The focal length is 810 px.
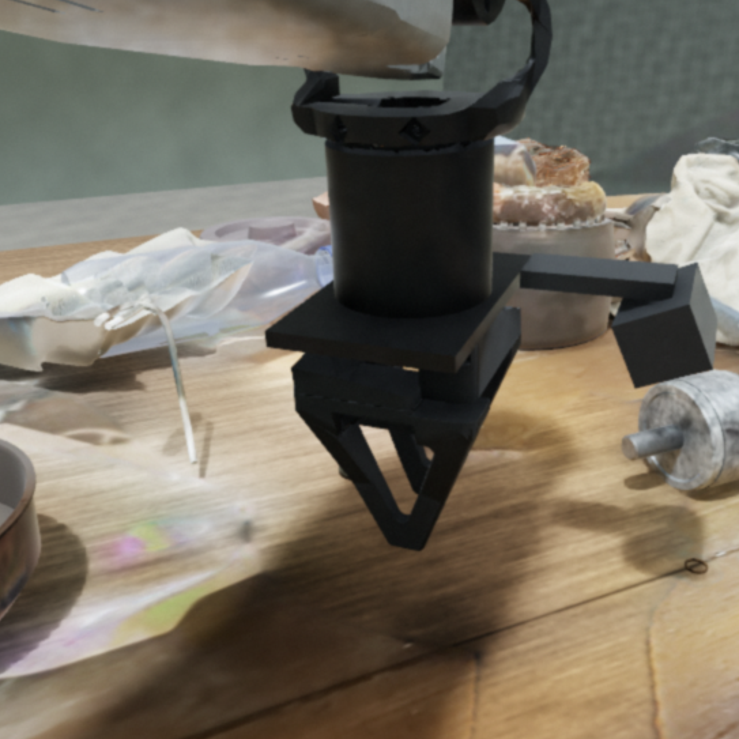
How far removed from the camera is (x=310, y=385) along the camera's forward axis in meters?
0.282

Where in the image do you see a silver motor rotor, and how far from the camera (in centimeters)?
(700, 453), 36.4 centimeters

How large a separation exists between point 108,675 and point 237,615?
0.164 ft

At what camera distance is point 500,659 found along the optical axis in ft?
0.938

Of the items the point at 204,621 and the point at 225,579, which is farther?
the point at 225,579

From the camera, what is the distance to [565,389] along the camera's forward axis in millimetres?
492

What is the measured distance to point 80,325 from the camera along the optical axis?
0.470 meters

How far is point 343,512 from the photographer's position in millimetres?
376

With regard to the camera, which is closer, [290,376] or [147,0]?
[147,0]

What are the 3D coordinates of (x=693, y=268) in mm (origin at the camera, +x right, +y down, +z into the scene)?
(107, -33, 267)

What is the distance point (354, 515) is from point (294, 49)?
9.31 inches

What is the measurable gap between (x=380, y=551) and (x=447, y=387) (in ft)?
0.351

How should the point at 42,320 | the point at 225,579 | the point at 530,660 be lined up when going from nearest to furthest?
the point at 530,660, the point at 225,579, the point at 42,320

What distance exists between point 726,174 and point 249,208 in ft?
2.323

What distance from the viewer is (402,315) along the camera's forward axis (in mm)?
270

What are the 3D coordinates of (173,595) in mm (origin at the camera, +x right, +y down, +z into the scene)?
(-78, 90, 325)

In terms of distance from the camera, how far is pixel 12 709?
0.274 metres

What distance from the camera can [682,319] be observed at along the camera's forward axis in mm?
240
